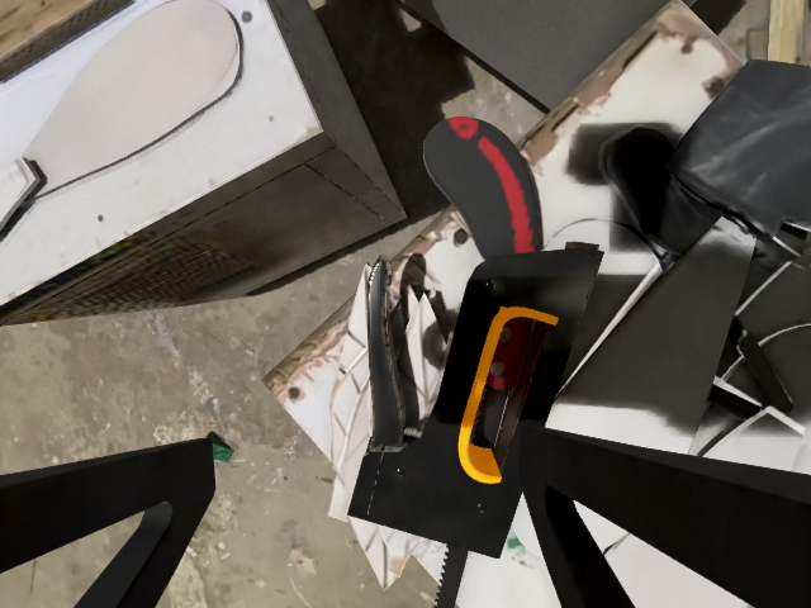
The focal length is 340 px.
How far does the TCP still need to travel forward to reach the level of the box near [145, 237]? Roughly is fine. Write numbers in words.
Sixteen centimetres

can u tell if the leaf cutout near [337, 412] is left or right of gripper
Left

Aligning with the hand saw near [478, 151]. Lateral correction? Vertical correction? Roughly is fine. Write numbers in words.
Right by five centimetres; up by ten centimetres

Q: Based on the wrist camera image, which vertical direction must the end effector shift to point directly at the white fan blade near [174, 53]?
Up

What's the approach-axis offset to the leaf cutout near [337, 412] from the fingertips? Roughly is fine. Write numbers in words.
Twelve centimetres

